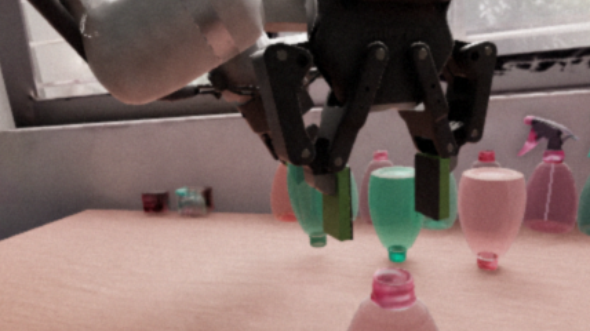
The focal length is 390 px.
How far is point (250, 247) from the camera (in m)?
0.657
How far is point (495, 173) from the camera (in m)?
0.522
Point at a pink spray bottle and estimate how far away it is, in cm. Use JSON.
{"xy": [547, 215], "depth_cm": 63.0}
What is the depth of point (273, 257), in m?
0.613
